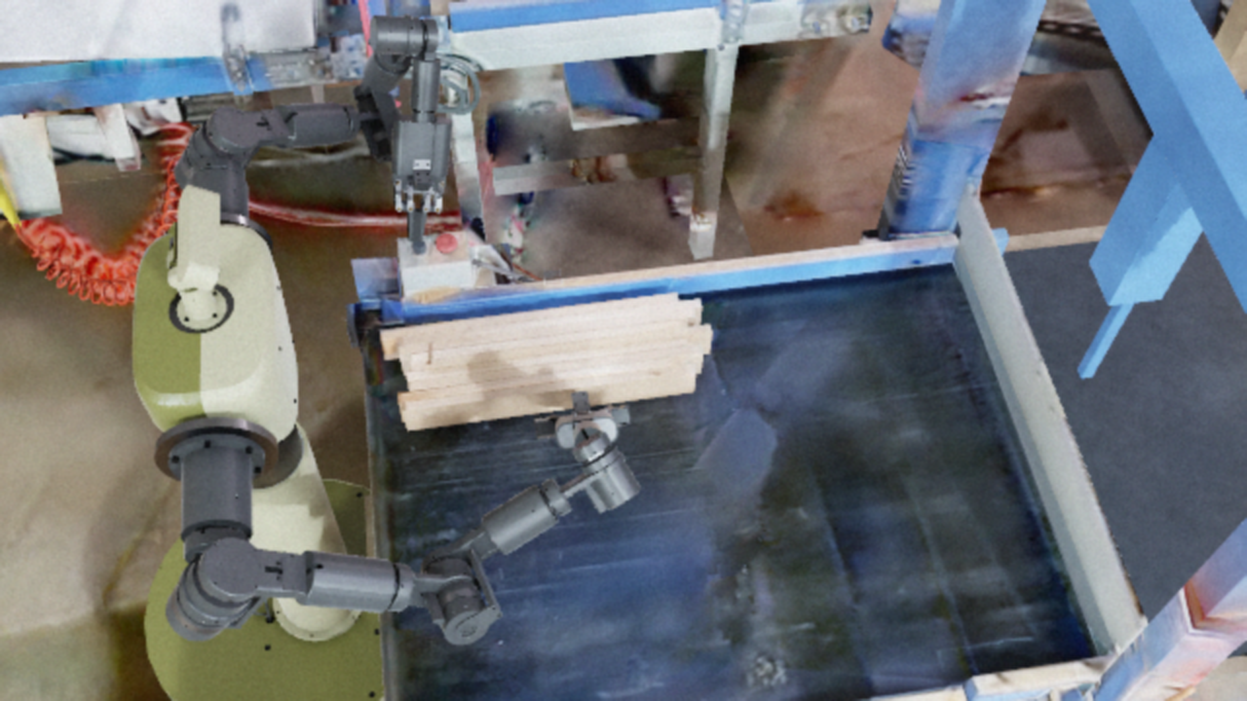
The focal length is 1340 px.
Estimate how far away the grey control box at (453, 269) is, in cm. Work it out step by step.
Physical span ~ 20.7 cm
Edges: (401, 275), (511, 263)
Span in the image = sqrt((511 - 401)**2 + (275 - 263)**2) = 111 px
Distance = focal length * physical span / span in the image = 1340 * 20.7 / 111 = 249.9 cm
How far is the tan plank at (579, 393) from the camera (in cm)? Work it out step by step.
Physical span ~ 50.2 cm
Edges: (404, 416), (695, 378)
Span in the image = sqrt((695 - 404)**2 + (416 - 378)**2) = 293 px
Distance = focal length * physical span / span in the image = 1340 * 50.2 / 293 = 229.6 cm
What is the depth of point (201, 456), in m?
1.833
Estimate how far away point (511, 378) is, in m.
2.297
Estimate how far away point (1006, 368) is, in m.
2.325
